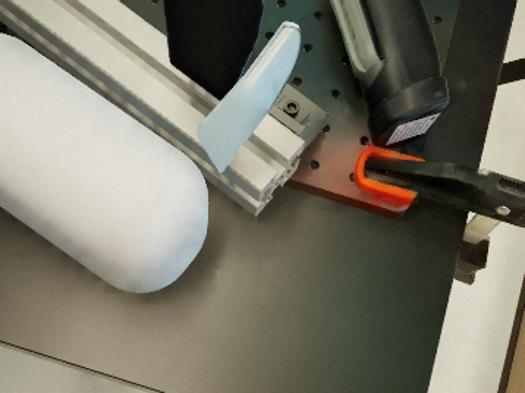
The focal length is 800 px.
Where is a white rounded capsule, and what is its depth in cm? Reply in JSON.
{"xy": [9, 122], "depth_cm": 37.3}
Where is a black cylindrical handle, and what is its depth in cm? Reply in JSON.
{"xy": [370, 34], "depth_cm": 45.7}
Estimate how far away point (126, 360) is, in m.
0.437
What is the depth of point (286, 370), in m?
0.450
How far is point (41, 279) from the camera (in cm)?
44.4
